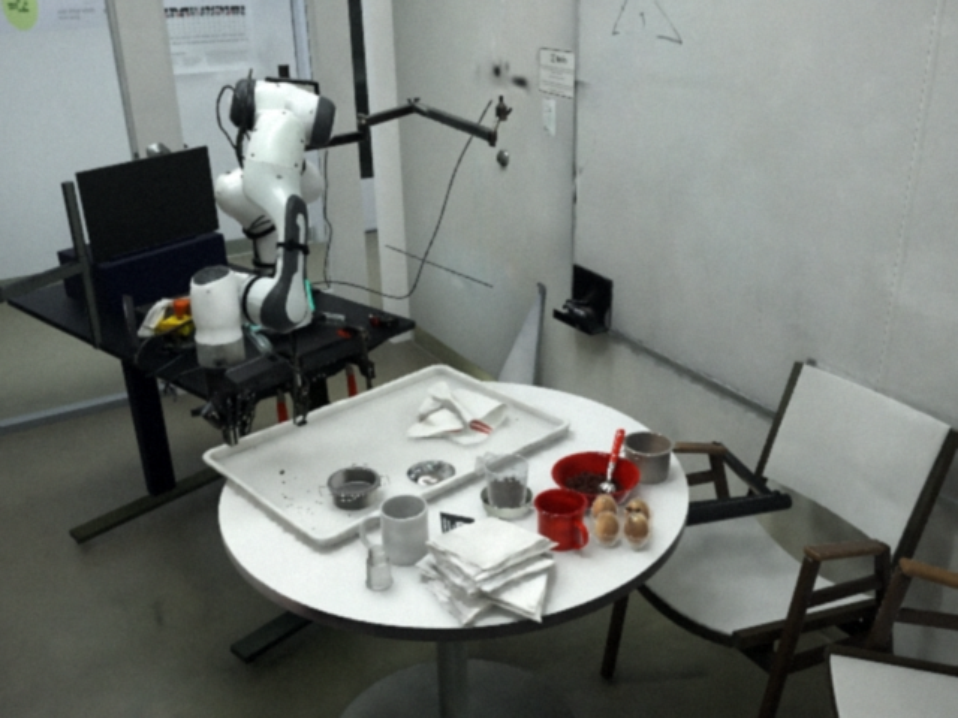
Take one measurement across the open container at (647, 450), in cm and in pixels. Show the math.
Actual size ~ 9.3 cm
Opposite edges: (623, 451), (670, 464)
Size in pixels = sqrt((670 - 623)**2 + (464 - 451)**2) = 49 px
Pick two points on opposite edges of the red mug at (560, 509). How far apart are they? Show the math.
Actual size ~ 11.4 cm
Opposite edges: (559, 487), (562, 551)
Size in pixels = sqrt((562 - 559)**2 + (551 - 487)**2) = 64 px
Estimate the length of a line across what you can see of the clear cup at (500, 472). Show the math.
Actual size ~ 10.4 cm
Opposite edges: (499, 506), (502, 453)
Size in pixels = sqrt((502 - 499)**2 + (506 - 453)**2) = 53 px
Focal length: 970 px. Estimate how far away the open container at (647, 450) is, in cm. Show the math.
Distance from the camera = focal length * actual size / size in pixels = 970 * 9.3 / 49 = 184.1 cm
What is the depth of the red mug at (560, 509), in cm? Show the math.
Distance from the camera = focal length * actual size / size in pixels = 970 * 11.4 / 64 = 172.8 cm
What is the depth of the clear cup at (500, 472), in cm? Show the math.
Distance from the camera = focal length * actual size / size in pixels = 970 * 10.4 / 53 = 190.3 cm
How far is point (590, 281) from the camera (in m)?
3.063
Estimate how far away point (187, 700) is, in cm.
236.1
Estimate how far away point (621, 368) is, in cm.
304.9
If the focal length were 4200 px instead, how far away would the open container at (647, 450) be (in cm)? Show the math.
Distance from the camera = focal length * actual size / size in pixels = 4200 * 9.3 / 49 = 797.1 cm
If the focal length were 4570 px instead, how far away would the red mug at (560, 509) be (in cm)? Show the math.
Distance from the camera = focal length * actual size / size in pixels = 4570 * 11.4 / 64 = 814.0 cm
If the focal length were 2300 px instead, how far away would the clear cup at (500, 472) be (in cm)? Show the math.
Distance from the camera = focal length * actual size / size in pixels = 2300 * 10.4 / 53 = 451.3 cm
